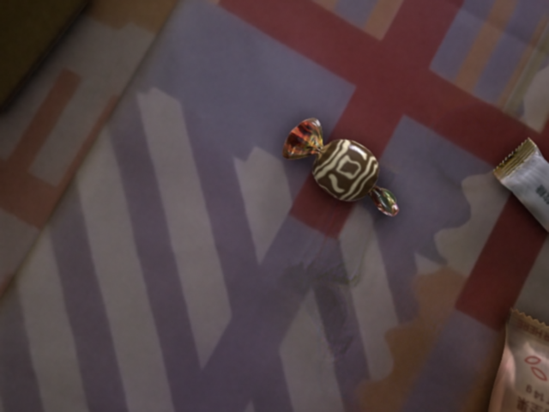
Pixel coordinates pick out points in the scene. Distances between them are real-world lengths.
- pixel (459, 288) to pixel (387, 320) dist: 4 cm
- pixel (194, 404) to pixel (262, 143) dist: 12 cm
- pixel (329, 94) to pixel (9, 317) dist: 17 cm
